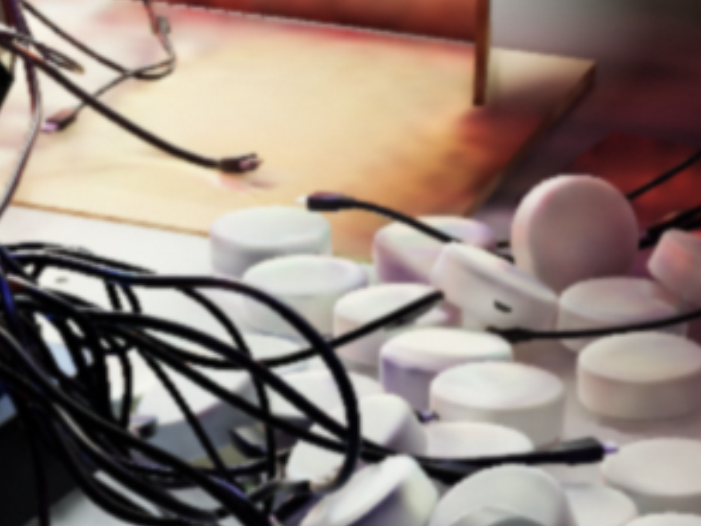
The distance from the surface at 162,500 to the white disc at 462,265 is 0.31 meters.
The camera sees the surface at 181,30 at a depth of 2.12 meters.
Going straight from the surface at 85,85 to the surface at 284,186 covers 0.17 meters.
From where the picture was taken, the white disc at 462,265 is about 1.71 meters away.
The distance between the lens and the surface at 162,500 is 1.43 meters.
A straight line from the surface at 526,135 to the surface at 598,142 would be 0.03 meters long.
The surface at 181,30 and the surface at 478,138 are 0.22 meters apart.
